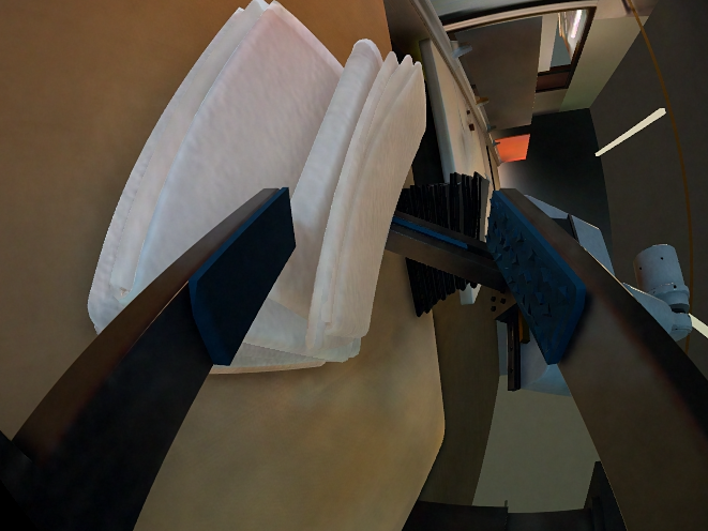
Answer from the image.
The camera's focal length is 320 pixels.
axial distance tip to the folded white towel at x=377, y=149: 5.5 cm
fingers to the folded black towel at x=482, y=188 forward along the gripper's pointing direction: 32.0 cm
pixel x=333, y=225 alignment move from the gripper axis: left: 2.1 cm and down: 1.1 cm
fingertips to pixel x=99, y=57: 16.0 cm
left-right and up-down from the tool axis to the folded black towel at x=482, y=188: right: 12.0 cm and down: 8.6 cm
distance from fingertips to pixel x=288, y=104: 7.7 cm
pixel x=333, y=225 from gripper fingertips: 3.1 cm
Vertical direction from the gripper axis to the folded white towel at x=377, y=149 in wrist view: up
